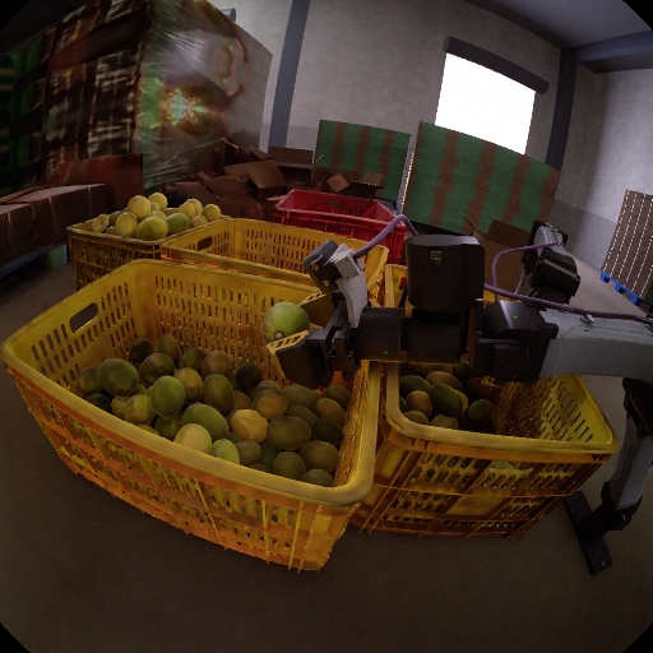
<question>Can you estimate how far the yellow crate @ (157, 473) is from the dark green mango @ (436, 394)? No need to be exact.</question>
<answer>Around 50 centimetres.</answer>
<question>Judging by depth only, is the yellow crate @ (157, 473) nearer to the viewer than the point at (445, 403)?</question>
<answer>Yes.</answer>
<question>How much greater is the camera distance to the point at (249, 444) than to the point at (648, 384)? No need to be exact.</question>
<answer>Around 21 centimetres.</answer>
